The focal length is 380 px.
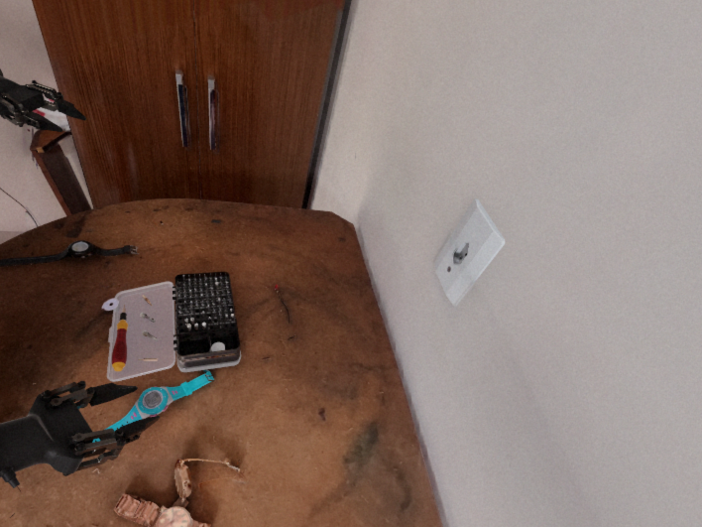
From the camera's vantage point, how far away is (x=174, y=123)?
1138 millimetres

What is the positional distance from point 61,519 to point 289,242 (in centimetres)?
57.2

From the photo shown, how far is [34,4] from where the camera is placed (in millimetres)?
878

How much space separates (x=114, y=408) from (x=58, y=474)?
0.094m

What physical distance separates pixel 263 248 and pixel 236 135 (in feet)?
1.940

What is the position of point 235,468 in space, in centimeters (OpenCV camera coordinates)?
(-15.1, 26.5, 46.6)

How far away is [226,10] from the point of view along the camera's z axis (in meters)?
0.967

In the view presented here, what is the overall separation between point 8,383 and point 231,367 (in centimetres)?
29.9

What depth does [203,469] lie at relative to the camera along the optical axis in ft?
1.550

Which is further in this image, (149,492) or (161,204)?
(161,204)

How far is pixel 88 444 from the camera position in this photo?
1.218 ft

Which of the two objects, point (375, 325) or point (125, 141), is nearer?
point (375, 325)

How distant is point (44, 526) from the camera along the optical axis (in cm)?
39.0

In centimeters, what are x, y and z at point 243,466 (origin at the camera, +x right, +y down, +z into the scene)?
(-14.7, 27.4, 48.8)

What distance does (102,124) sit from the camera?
1101mm

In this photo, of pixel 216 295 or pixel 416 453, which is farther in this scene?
pixel 216 295

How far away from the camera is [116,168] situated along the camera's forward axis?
1.205 meters
